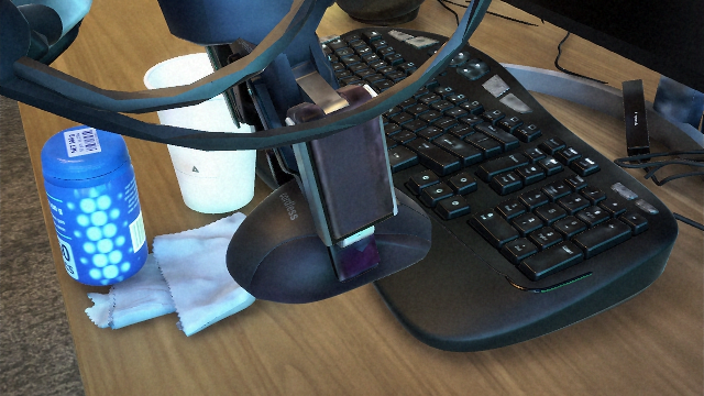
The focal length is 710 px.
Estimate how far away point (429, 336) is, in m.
0.43
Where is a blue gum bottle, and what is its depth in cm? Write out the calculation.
Location: (117, 252)
Edges: (76, 126), (115, 283)
Span in pixels = sqrt((115 - 76)^2 + (283 - 126)^2) = 162 px
Real span ≈ 10.9 cm
Depth = focal length * real span / span in pixels = 710 * 10.9 / 162 = 47.8 cm
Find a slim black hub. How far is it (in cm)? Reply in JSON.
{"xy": [635, 121], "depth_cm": 65.4}
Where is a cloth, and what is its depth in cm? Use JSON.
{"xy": [193, 274], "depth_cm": 49.2}
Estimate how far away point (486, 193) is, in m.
0.53
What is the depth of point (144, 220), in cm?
56.3
